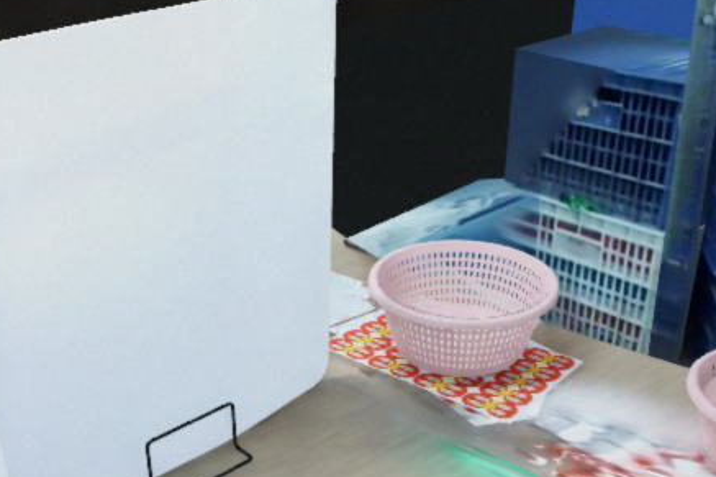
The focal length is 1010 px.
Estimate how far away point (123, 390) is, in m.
1.32
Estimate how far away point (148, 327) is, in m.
1.30
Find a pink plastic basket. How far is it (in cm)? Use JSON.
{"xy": [446, 328], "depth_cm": 154.2}
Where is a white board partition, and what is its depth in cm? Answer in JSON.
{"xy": [110, 207], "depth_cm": 119.2}
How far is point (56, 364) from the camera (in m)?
1.22
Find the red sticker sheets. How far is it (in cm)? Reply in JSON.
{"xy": [361, 345], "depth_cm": 171.5}
